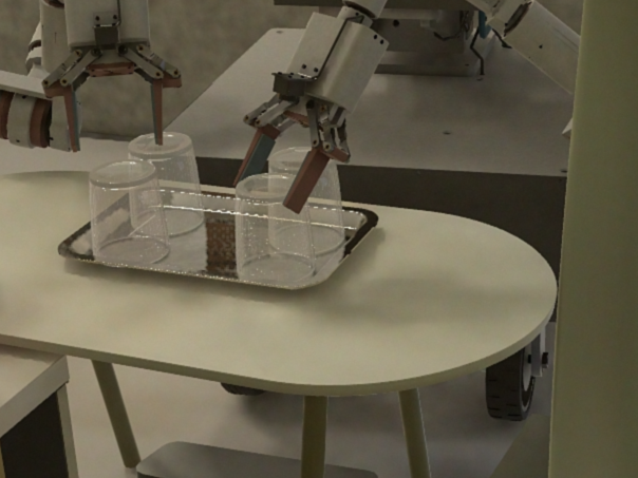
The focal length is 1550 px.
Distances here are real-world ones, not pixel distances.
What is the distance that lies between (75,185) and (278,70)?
50.5 centimetres

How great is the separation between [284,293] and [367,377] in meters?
0.194

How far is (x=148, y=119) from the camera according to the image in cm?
308.9

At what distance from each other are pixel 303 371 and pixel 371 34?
35.2 centimetres

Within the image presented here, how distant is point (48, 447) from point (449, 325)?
0.398m

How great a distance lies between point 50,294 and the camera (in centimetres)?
156.0

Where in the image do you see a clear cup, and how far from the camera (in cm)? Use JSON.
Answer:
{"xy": [119, 183], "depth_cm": 157.4}

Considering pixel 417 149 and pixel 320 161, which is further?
pixel 417 149

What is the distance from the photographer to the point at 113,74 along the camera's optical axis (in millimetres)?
1621

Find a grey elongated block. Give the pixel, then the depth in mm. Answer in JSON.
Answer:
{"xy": [192, 473], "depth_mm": 1909}

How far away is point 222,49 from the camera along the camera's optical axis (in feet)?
9.689

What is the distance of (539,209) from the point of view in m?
1.836

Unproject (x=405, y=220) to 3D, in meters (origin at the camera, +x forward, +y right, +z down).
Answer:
(1.686, 0.094, -0.021)

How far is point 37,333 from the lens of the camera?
148.1 cm

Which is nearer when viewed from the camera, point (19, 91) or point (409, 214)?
point (409, 214)

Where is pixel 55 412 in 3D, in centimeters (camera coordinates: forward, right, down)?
(147.6, -25.1, 16.5)

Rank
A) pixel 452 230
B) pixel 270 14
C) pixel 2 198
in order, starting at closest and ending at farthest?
pixel 452 230, pixel 2 198, pixel 270 14

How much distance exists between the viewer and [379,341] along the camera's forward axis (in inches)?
56.29

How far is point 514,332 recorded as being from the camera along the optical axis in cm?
143.1
